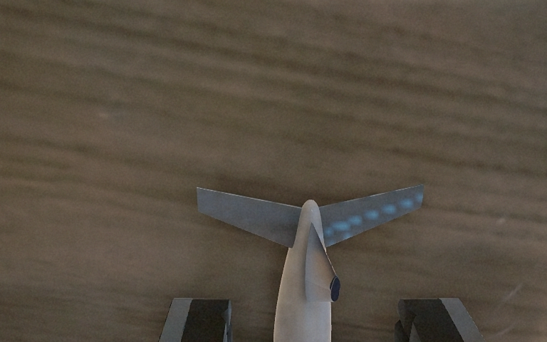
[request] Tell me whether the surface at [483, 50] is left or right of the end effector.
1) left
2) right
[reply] 2) right
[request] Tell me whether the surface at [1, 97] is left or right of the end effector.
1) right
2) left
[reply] 2) left
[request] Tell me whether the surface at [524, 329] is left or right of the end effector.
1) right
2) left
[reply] 1) right
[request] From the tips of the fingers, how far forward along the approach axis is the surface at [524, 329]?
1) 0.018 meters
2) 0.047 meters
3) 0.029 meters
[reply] 1) 0.018 meters
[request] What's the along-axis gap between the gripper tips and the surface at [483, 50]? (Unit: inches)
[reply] 0.7 inches
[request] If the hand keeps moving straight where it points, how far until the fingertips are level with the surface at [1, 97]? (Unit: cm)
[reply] 1.2 centimeters
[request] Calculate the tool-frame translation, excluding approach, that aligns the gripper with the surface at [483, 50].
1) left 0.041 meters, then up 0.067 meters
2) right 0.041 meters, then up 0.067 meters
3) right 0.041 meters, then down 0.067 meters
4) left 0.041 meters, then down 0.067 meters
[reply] 2) right 0.041 meters, then up 0.067 meters
